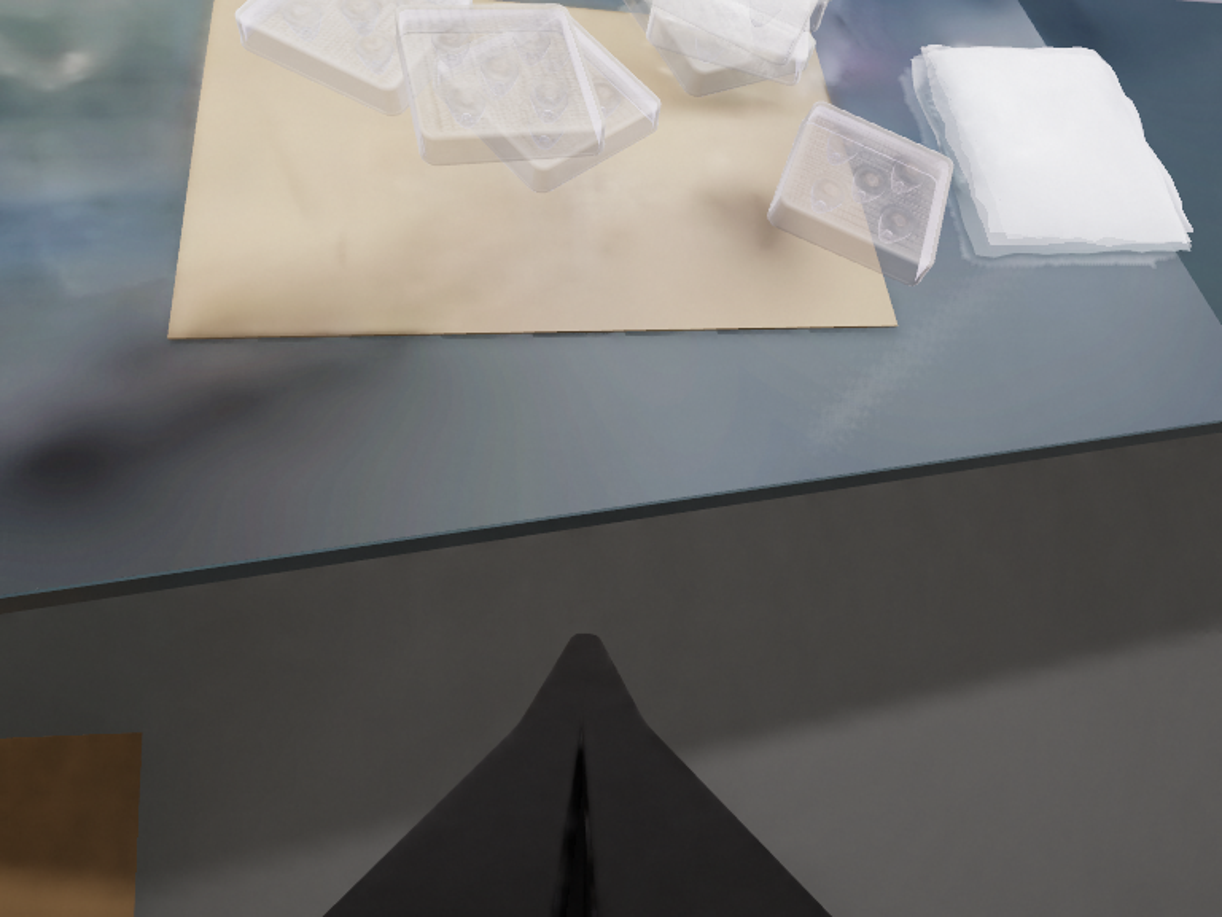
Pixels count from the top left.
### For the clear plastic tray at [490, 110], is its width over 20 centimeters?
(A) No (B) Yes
(A)

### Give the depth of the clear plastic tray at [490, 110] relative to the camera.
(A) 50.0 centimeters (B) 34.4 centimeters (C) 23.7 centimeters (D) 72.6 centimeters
(B)

